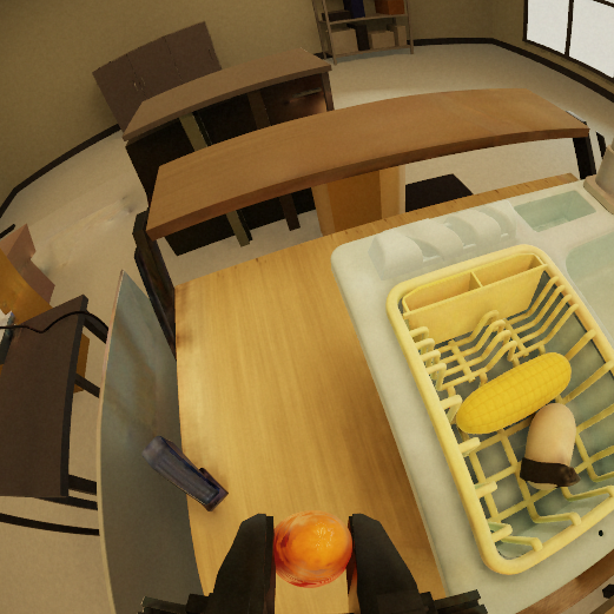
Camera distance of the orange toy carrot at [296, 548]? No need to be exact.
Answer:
I'd say 0.07m.
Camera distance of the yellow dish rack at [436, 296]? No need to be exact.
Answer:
I'd say 0.21m.
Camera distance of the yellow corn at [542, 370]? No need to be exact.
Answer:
I'd say 0.17m.
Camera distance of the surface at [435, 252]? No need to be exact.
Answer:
I'd say 0.21m.
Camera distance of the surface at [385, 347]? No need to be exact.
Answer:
I'd say 0.19m.
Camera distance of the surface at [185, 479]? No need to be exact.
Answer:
I'd say 0.22m.
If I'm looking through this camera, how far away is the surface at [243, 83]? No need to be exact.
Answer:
It's 0.97m away.
